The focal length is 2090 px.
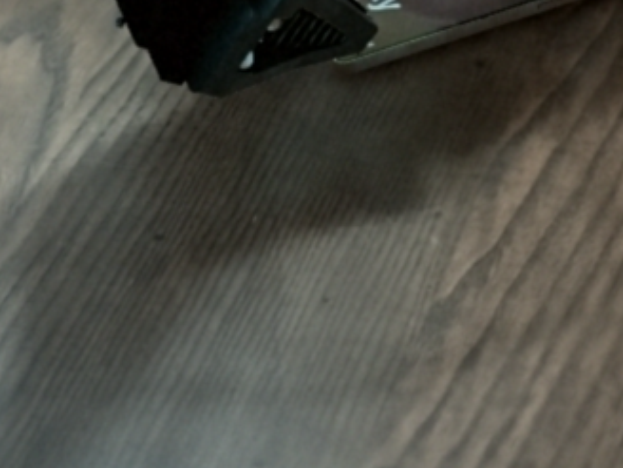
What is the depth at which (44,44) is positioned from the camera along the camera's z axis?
947 mm

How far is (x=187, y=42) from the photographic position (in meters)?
0.84

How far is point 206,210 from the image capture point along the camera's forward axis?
2.899 ft

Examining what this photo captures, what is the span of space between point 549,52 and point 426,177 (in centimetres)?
9.0

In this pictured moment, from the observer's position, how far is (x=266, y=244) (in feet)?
2.86

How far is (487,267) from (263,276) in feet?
0.30

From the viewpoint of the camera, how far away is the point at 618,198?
0.88m

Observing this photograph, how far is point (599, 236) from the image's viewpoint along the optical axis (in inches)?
34.10

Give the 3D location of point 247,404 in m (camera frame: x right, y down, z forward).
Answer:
(-0.025, 0.067, 0.822)

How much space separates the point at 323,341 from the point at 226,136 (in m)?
0.12

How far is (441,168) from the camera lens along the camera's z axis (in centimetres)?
89.2

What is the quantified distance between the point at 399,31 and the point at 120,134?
13.2 cm

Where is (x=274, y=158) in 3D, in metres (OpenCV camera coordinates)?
(-0.016, -0.032, 0.899)

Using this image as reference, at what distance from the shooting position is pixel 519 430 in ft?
2.66

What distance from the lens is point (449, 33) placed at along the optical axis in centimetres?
93.1

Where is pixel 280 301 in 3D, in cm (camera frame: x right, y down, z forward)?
(-1.3, 2.7, 85.3)

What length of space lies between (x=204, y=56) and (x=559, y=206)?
16.3cm
